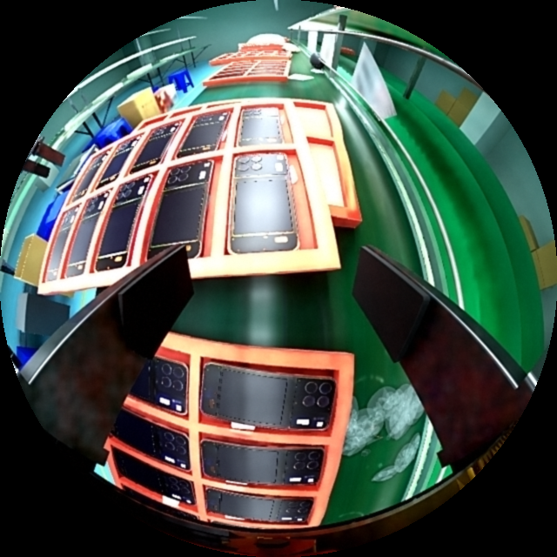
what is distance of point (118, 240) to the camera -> Roughly 7.7 inches.
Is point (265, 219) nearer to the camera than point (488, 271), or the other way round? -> Point (265, 219), by the look of it.
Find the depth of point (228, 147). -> It's 9.4 inches away.
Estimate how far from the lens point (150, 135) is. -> Somewhere near 10.7 inches.
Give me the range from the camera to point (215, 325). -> It's about 9.6 inches away.
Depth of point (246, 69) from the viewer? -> Close to 22.2 inches.
